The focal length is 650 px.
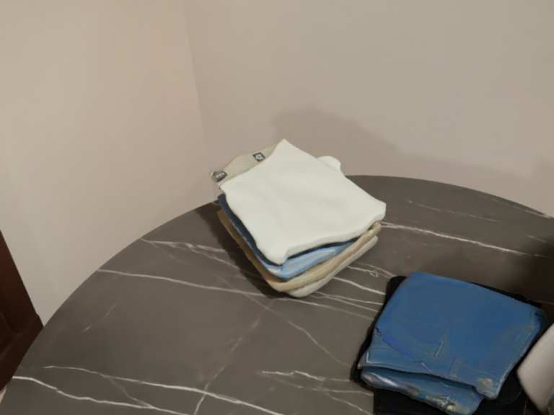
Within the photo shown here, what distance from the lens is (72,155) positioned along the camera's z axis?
4.799 feet

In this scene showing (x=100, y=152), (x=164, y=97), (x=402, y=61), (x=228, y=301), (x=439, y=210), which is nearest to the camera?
(x=228, y=301)

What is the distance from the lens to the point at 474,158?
177.2 cm

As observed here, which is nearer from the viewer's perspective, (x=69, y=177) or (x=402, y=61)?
(x=69, y=177)

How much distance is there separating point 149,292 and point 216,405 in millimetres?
317

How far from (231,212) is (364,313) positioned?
0.325 meters

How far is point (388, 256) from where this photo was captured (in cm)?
135.9

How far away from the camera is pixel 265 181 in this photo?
4.252 ft

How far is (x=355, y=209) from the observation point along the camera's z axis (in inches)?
49.94

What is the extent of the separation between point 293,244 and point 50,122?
1.966 feet

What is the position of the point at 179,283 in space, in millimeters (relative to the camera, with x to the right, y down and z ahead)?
(-199, 156, 1341)

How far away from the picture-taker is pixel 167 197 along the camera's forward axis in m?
1.915

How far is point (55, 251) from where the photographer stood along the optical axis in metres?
1.464

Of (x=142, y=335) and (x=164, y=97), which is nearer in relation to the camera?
(x=142, y=335)

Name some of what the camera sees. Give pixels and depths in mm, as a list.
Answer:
- blue denim shorts [441,348]: 1097 mm
- folded white garment [298,202]: 1263 mm

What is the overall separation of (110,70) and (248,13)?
427mm

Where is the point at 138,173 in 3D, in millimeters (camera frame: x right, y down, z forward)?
(-369, -91, 1737)

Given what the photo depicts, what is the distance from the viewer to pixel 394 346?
111.2 centimetres
